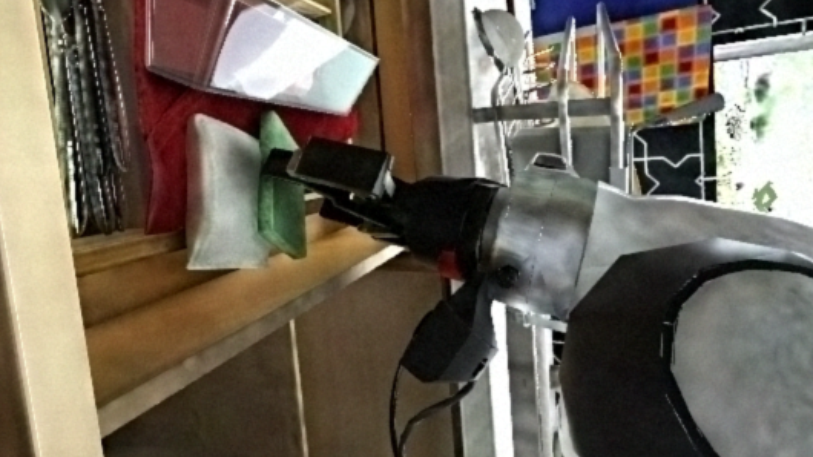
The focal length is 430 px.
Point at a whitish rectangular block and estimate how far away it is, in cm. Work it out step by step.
Position in the image: (227, 220)
Endpoints: (227, 124), (227, 267)
Apparent span = 267 − 124 = 143 px
True span ≈ 10.1 cm
Depth = focal length × true span ÷ apparent span = 430 × 10.1 ÷ 143 = 30.4 cm
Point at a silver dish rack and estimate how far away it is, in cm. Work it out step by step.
Position in the image: (508, 112)
Endpoints: (472, 109), (622, 82)
Apparent span = √((622 − 472)² + (109 − 82)²) = 152 px
True span ≈ 12.7 cm
Depth = focal length × true span ÷ apparent span = 430 × 12.7 ÷ 152 = 35.9 cm
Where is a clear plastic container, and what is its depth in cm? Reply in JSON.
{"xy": [203, 14], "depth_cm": 23.1}
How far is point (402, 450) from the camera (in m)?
0.323
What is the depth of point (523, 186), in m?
0.253
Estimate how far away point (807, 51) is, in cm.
84.9
